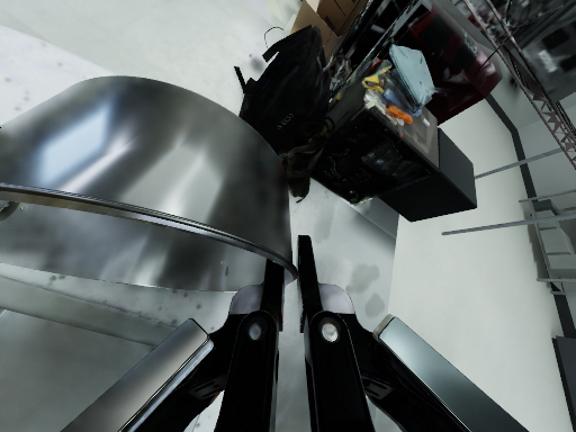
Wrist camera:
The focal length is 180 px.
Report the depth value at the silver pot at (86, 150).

Close to 4.0cm.

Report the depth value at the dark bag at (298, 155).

Close to 73.7cm.

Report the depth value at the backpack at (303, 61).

Close to 53.9cm.

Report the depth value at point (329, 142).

Close to 74.1cm.

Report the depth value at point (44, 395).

Close to 14.1cm.

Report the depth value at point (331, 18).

Close to 84.4cm.

